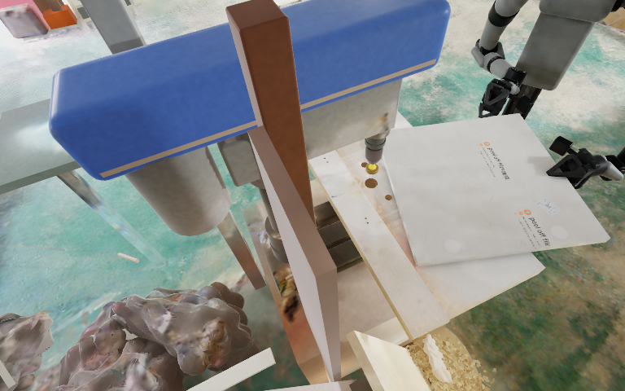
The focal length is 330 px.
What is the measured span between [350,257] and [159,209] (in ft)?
1.882

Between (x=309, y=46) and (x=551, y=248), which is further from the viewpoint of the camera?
(x=551, y=248)

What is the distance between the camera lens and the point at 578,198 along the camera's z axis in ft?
2.696

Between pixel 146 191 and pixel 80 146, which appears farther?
pixel 146 191

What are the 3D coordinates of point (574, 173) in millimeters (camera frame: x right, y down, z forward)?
(674, -56, 847)

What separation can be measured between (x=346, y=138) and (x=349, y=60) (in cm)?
20.3

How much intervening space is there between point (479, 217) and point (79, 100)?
831 mm

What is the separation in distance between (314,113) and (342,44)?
14.6 cm

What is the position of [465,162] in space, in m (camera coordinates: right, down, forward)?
(0.426, -0.092, 0.917)

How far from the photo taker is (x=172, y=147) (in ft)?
1.588

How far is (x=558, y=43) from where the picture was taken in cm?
116.6

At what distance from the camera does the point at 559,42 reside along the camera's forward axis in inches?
45.78

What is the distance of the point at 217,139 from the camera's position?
1.668ft

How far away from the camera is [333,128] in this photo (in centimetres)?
64.6

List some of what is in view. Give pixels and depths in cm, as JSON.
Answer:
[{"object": "light grey panel", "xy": [487, 168], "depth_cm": 89.9}]

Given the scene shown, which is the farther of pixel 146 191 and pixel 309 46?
pixel 146 191

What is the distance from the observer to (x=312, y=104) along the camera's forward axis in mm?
531

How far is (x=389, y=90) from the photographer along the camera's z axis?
63.2 centimetres
